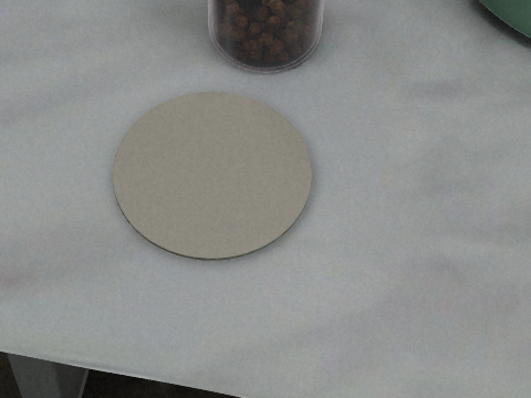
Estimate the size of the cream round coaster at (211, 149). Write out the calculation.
Actual size ≈ 12.5 cm
Edges: (113, 176), (311, 176)
Size in pixels = 311 − 113 = 198 px
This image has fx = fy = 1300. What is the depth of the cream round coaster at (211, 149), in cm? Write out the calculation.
Distance from the camera = focal length × actual size / size in pixels = 1300 × 12.5 / 198 = 82.1 cm
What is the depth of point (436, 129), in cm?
85.2
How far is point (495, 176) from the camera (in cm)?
83.5
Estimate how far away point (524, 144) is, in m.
0.849
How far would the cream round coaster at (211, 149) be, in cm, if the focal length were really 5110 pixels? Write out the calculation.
Distance from the camera = focal length × actual size / size in pixels = 5110 × 12.5 / 198 = 322.6 cm
